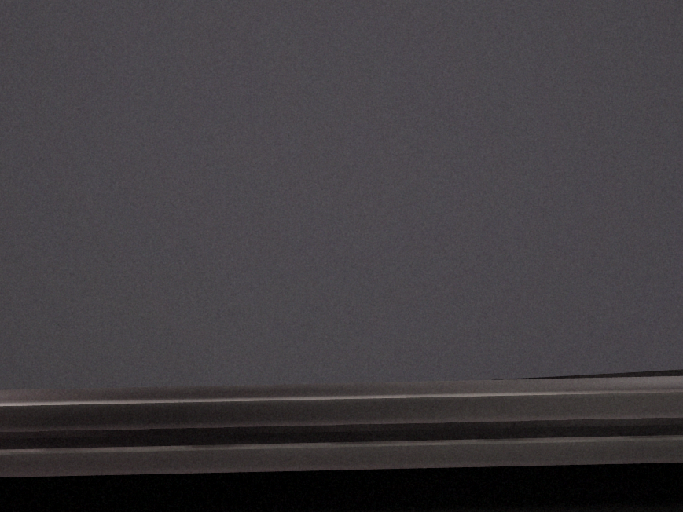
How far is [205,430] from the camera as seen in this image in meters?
0.511

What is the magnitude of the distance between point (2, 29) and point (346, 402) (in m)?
0.167

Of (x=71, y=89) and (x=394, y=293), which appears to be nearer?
(x=71, y=89)

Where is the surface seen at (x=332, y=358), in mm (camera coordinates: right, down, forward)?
(-3, 35, 506)

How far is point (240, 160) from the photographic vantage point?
0.477 meters

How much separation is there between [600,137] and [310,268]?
106 millimetres

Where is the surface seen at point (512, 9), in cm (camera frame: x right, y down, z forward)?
(5.4, -7.8, 46.3)

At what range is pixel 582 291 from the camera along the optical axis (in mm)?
502

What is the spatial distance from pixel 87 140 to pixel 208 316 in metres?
0.073

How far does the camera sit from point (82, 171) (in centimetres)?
47.8

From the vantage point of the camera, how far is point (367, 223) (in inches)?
19.20

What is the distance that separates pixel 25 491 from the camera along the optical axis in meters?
0.549

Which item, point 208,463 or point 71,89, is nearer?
point 71,89

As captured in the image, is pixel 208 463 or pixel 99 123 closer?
pixel 99 123

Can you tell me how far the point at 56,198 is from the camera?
48.1 cm

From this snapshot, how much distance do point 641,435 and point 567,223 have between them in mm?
83

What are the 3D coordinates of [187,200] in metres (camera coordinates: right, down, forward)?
(-0.051, -0.018, 0.482)

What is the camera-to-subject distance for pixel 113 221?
48.4 centimetres

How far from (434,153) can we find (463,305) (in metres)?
0.056

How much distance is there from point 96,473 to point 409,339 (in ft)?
0.387

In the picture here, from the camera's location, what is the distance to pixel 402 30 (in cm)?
46.3
